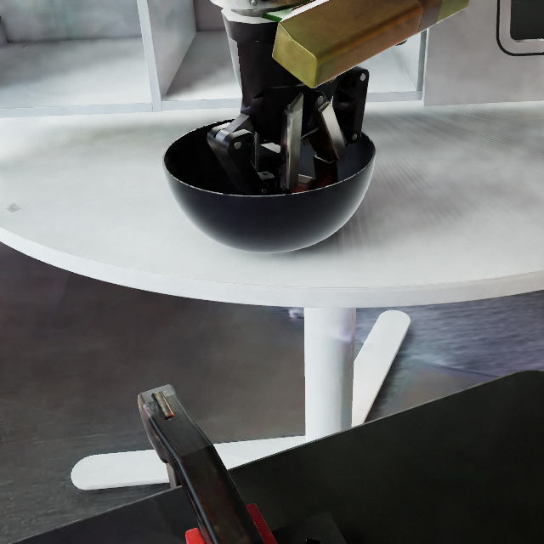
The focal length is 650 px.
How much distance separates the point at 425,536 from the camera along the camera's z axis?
0.820 feet

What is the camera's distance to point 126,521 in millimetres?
261

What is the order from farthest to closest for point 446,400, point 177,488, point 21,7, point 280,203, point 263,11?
point 21,7 > point 280,203 > point 263,11 > point 446,400 > point 177,488

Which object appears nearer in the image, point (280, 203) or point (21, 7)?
point (280, 203)

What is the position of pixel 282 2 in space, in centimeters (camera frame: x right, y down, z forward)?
(0.6, -16.1, 39.3)

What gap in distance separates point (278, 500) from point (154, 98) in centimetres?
44.4

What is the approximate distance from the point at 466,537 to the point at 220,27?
0.746 metres

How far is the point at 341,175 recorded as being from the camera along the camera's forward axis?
1.886ft

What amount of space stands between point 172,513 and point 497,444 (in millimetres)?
143

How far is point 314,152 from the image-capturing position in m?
0.595

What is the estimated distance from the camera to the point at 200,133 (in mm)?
576

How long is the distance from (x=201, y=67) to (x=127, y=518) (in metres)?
0.548

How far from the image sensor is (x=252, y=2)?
39.3 centimetres

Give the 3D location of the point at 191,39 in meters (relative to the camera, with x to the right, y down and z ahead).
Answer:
(-0.100, -0.288, 0.812)

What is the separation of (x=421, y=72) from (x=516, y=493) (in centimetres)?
42.9

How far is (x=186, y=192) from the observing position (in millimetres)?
479

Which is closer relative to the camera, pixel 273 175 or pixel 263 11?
pixel 263 11

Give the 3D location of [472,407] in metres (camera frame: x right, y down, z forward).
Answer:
(0.094, 0.064, 0.308)

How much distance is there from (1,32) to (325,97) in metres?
0.557

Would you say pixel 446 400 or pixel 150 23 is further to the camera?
pixel 150 23

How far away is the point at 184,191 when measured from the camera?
480 mm

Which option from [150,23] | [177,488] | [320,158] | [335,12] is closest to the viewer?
[177,488]

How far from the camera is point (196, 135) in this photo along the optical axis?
0.573 meters
